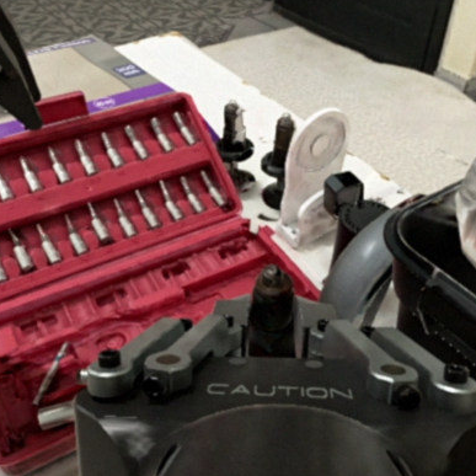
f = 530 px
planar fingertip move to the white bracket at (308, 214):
3.2 cm to the right, 0.9 cm up
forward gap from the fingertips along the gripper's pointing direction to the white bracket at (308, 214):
21.7 cm
